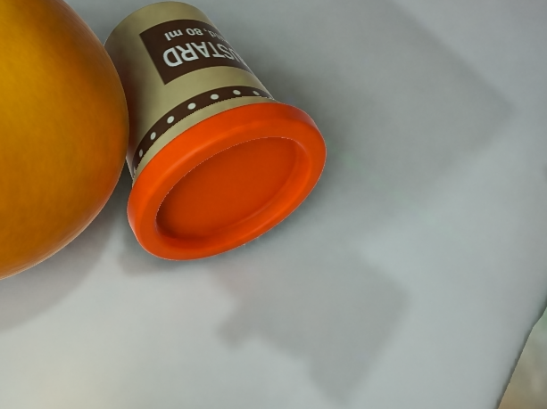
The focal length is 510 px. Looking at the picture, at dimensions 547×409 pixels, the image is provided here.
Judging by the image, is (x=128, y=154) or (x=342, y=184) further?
(x=342, y=184)

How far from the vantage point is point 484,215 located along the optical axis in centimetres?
19.8

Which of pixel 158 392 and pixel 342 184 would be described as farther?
pixel 342 184

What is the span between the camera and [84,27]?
0.357 ft

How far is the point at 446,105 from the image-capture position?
8.69 inches

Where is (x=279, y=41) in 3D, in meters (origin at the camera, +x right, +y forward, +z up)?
(0.002, 0.203, 0.063)

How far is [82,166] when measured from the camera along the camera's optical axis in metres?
0.097

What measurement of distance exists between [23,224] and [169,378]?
2.29 inches

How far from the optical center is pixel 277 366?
0.139 m

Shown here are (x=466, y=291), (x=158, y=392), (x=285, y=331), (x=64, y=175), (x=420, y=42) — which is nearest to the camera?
(x=64, y=175)

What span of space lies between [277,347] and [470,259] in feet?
0.272

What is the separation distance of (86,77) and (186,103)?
0.076 feet

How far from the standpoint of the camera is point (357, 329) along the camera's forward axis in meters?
0.154

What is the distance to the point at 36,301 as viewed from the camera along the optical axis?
124mm

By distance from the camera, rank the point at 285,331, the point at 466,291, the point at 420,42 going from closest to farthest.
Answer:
the point at 285,331 < the point at 466,291 < the point at 420,42

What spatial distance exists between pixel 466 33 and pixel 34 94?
218 mm

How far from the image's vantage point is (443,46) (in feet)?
0.787

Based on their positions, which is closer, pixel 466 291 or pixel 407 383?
pixel 407 383

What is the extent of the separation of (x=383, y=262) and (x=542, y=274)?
67 millimetres

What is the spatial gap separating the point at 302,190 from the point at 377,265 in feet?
0.149

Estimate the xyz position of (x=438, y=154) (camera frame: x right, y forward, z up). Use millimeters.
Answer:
(64, 205, 19)

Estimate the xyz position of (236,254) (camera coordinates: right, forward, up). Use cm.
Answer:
(-1.1, 15.1, -1.5)

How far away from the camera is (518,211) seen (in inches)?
8.09
